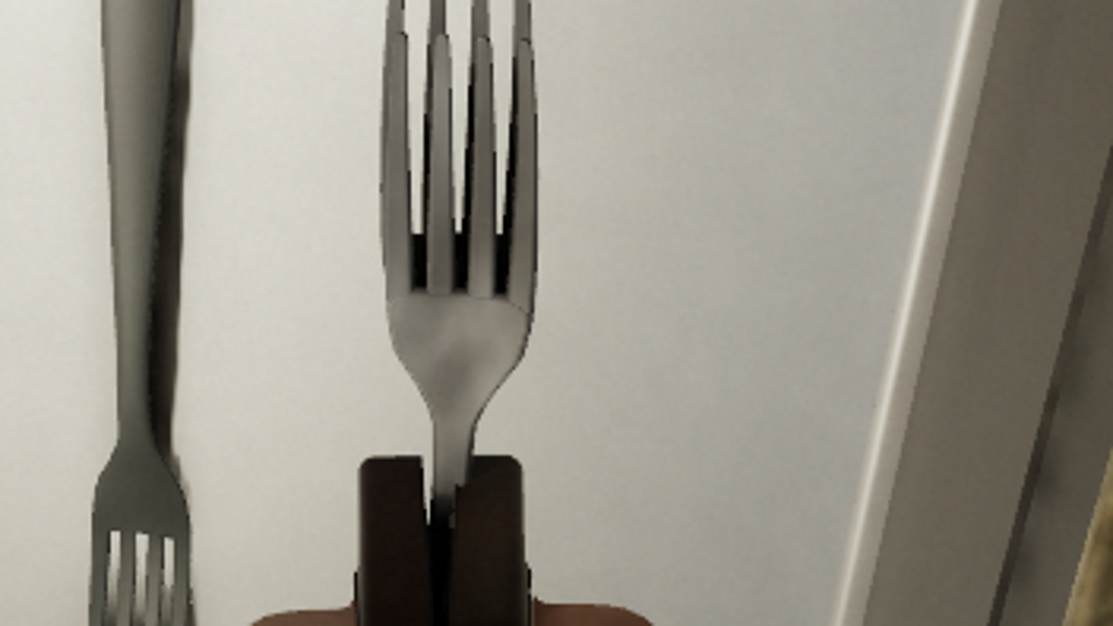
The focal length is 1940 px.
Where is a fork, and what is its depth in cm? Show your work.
Location: (472, 365)
Edges: (392, 339), (528, 339)
Apparent size = 528 − 392 = 136 px
True size ≈ 1.4 cm
Depth = focal length × true size / apparent size = 1940 × 1.4 / 136 = 20.0 cm
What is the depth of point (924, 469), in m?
0.357
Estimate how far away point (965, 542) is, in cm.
31.3
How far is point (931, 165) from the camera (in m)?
0.365
